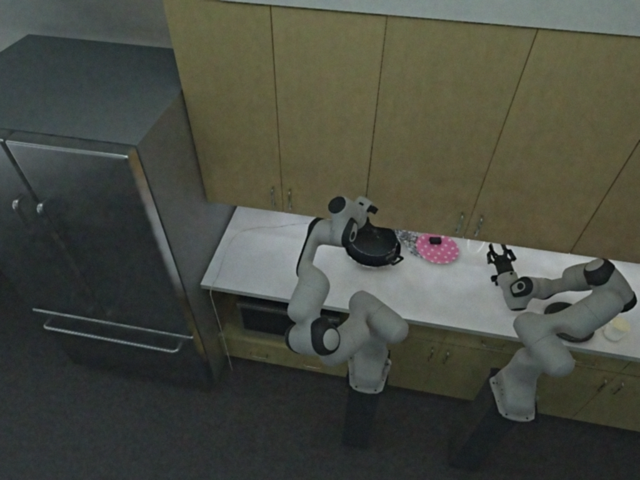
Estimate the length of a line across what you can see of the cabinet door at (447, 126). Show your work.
Physical span ≈ 45.0 cm
Edges: (375, 118), (500, 133)
Span in pixels = √((500 − 375)² + (133 − 118)²) = 126 px
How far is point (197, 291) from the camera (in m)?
2.222
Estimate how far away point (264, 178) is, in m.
1.979
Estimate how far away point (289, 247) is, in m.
2.399
